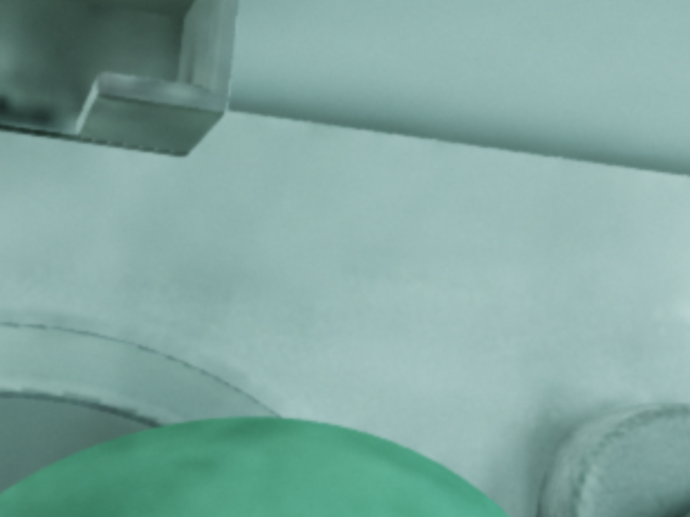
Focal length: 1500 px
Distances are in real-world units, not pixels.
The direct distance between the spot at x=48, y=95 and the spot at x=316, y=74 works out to seventy-one millimetres.
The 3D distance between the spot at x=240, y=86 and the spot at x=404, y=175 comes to thirty-four millimetres.
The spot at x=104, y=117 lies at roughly one hundred seventy-three millimetres from the camera.
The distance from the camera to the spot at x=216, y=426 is one hundred eleven millimetres.
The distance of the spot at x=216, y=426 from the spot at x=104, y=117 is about seventy-one millimetres.
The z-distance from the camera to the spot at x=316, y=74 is two hundred forty-eight millimetres.
